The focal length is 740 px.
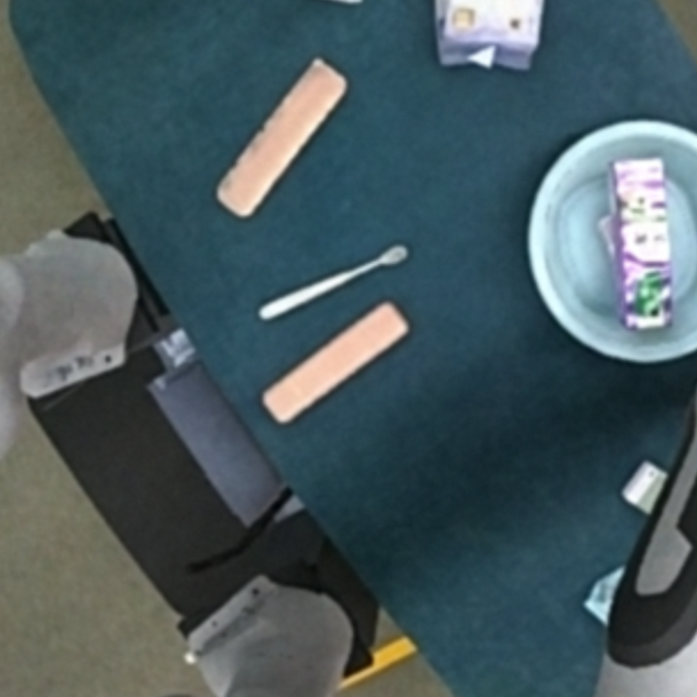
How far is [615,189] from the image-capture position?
734 mm

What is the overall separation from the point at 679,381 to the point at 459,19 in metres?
0.495

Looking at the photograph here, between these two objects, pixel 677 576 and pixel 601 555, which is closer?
pixel 677 576

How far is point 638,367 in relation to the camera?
0.831 m

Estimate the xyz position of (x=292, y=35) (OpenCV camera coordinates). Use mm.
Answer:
(-76, -368, 827)

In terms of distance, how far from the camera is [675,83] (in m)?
0.778

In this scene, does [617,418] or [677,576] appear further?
[617,418]

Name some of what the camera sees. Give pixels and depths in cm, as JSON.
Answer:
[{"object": "pink toothbrush case", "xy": [351, 345], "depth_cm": 85.2}, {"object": "purple toothpaste box", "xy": [643, 294], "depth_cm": 74.1}]

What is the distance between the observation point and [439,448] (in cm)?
87.3

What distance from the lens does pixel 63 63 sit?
0.865 m

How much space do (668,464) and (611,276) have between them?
24.7cm

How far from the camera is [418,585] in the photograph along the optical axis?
90.2cm

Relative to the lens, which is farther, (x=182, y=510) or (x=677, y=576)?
(x=182, y=510)

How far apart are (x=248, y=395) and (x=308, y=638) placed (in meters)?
0.295

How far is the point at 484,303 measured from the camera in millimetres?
843

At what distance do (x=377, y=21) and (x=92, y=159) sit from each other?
38.5cm

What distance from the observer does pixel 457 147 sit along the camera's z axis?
82.2 centimetres

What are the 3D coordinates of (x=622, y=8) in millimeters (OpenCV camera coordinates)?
(313, -409, 774)
